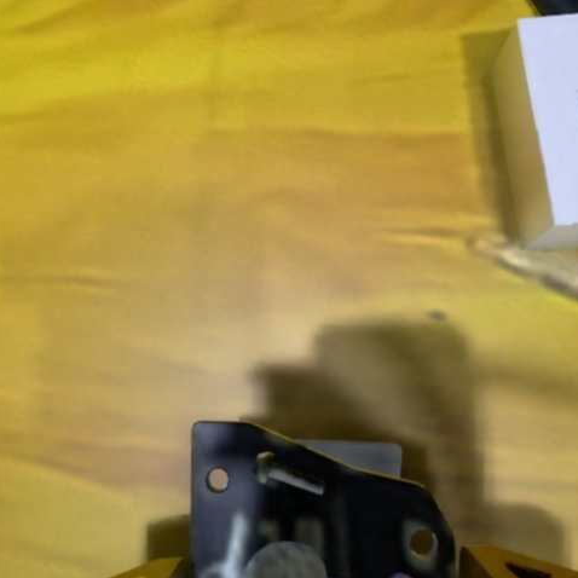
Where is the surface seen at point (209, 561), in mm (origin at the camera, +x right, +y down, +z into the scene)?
(-14, 50, 87)

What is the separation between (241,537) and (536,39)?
149mm

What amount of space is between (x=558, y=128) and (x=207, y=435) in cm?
11.9

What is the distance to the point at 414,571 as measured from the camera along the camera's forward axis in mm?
85

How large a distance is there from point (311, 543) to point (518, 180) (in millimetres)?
115

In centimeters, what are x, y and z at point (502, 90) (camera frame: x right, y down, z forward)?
(6.8, -6.3, 14.7)

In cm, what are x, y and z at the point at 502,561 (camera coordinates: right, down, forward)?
(3.4, 4.4, 7.5)

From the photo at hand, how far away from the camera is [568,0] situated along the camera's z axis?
0.151 metres

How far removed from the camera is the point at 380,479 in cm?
8.9

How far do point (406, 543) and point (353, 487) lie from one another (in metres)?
0.013

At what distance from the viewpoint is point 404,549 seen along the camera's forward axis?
0.086 meters

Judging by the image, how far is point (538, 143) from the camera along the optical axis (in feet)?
0.414

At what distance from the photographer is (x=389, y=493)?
0.289 feet

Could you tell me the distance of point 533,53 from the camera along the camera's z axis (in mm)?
132

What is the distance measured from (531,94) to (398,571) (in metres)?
0.124

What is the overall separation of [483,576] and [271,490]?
38 millimetres

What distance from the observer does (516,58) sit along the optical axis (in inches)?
5.38

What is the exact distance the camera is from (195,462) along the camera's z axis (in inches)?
3.60
